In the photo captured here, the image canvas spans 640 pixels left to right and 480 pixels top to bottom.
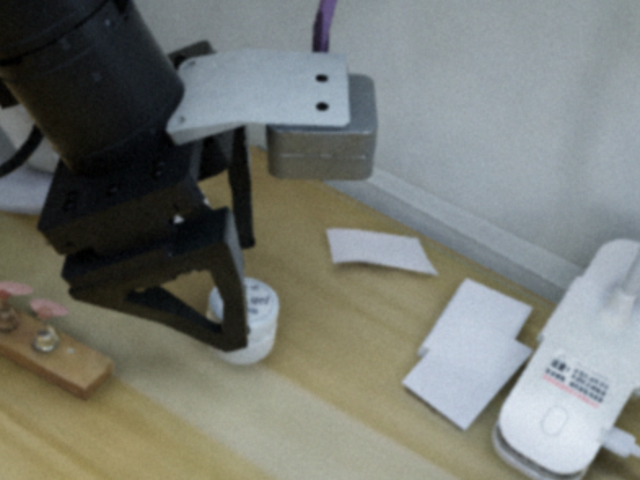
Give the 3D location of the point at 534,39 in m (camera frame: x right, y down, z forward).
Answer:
(0.104, -0.097, 0.470)

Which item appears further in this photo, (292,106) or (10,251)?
(10,251)

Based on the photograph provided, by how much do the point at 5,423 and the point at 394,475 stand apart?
173mm

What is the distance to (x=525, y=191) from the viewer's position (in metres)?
0.517

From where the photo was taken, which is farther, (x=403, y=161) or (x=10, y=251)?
(x=403, y=161)

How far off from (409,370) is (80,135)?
20.9 centimetres

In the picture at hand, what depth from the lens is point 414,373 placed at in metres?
0.471

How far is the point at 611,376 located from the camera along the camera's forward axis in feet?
1.464

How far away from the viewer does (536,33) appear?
1.534 ft

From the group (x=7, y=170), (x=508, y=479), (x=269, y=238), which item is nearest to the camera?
(x=7, y=170)

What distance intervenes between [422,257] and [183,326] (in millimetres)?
179

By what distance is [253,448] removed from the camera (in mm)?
433

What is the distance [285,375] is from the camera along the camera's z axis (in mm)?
468

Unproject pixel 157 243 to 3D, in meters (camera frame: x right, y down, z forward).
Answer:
(-0.061, 0.001, 0.362)

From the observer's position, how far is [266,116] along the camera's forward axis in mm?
358

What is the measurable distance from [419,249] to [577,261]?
87 millimetres

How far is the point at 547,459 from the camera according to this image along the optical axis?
0.434 metres

